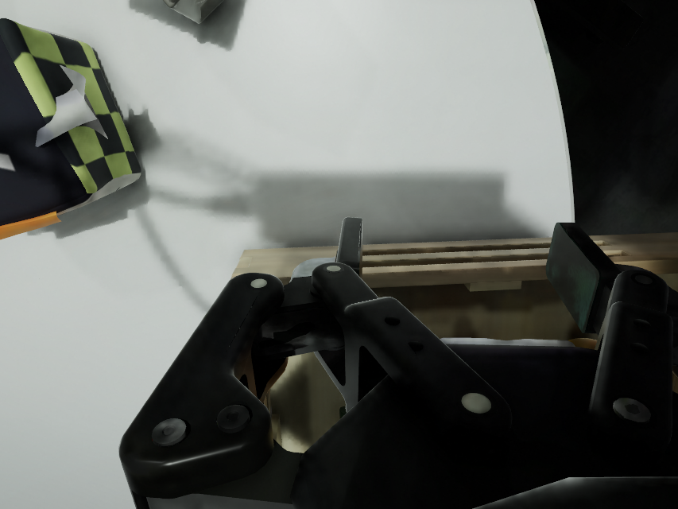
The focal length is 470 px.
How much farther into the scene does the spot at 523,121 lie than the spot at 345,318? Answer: 181 mm
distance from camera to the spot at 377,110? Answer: 281 mm
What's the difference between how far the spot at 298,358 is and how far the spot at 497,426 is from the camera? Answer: 255 mm
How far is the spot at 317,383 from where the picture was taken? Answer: 334 mm
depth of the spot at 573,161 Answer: 1041 mm
